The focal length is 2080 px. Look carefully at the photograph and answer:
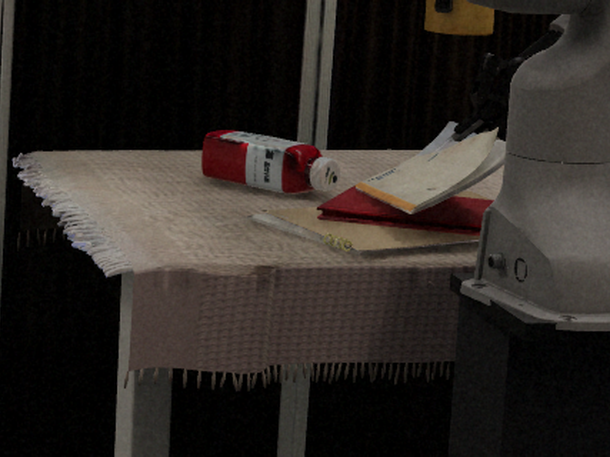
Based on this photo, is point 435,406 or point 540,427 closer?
point 540,427

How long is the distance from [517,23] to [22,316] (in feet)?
2.98

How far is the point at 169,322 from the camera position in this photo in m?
2.16

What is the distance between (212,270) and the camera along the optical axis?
2.15 m

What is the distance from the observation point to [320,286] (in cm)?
219.7

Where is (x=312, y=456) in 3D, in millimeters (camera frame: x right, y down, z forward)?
(11, 363, 3314)

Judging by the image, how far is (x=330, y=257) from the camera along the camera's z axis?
87.55 inches

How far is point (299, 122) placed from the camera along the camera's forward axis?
3163 mm

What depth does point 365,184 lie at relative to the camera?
2.45 meters

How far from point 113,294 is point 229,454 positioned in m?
0.32

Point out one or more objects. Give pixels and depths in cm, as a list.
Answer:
- fringed tablecloth (217,304): 215.9 cm
- beige stationery (383,242): 227.4 cm
- red bottle (230,163): 259.9 cm
- white notebook (400,189): 236.3 cm

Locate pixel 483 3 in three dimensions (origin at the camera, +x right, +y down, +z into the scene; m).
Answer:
(0.170, -0.214, 1.983)

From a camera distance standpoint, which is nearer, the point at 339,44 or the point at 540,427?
the point at 540,427

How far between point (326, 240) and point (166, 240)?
0.17 metres

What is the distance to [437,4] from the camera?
2.67 meters

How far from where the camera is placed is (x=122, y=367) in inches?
99.39

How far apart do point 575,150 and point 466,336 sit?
0.24m

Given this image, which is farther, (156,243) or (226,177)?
(226,177)
